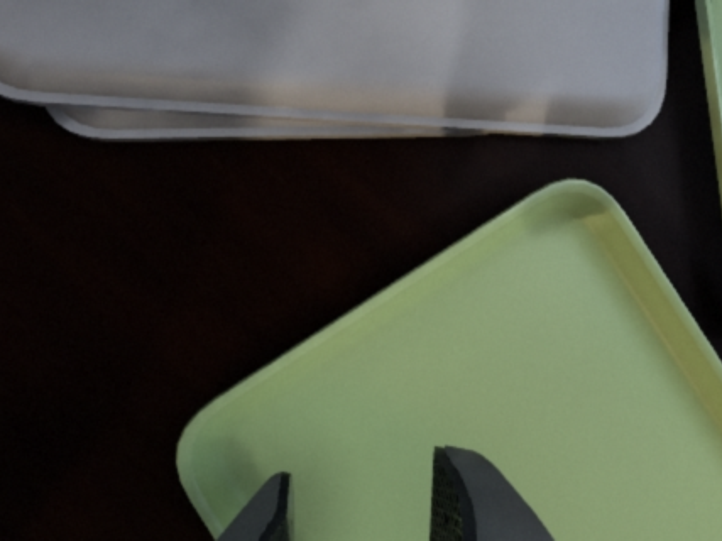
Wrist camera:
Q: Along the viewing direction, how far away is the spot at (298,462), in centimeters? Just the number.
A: 17.0
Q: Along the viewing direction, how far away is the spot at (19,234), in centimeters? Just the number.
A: 17.9
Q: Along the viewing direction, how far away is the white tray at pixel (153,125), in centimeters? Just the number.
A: 17.4
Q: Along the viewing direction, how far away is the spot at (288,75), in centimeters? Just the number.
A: 15.7
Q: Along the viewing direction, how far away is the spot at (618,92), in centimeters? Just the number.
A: 16.0
